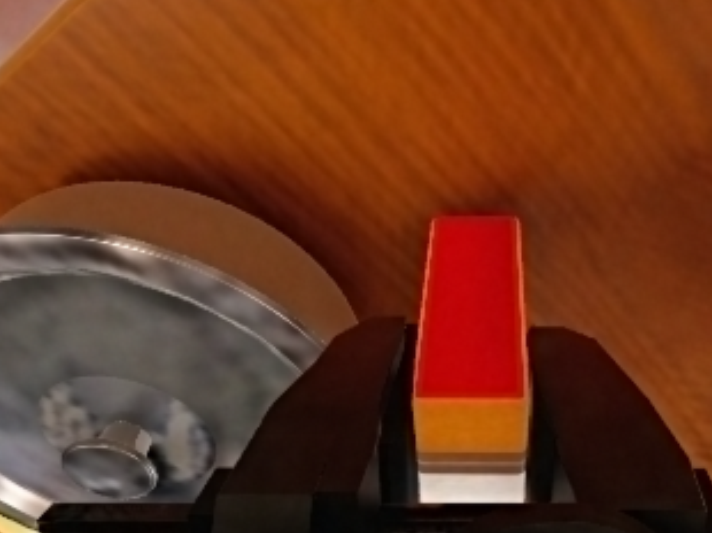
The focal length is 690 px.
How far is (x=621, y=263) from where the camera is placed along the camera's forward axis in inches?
5.42

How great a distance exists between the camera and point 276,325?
0.405 ft

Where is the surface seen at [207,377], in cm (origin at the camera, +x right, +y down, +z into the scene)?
(-2.6, 2.1, 13.7)

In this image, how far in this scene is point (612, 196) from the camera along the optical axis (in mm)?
128

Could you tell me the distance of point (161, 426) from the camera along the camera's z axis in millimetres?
147

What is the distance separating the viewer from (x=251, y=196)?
0.478 ft

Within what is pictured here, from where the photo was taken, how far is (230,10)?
0.122 m

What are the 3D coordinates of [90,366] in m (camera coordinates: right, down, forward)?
(-0.047, 0.018, 0.139)

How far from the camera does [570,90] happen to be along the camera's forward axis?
0.117 metres

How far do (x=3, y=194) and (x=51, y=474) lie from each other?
6.1 centimetres

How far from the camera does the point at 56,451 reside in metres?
0.158

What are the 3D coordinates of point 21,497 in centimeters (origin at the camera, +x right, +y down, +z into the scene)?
(-7.3, 5.2, 17.5)

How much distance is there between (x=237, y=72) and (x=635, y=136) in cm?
7.3

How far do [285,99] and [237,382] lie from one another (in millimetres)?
54

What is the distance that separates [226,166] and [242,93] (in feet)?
0.055

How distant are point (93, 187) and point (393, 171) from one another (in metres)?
0.057

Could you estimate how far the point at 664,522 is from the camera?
0.218 ft

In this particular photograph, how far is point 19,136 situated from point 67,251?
0.130ft
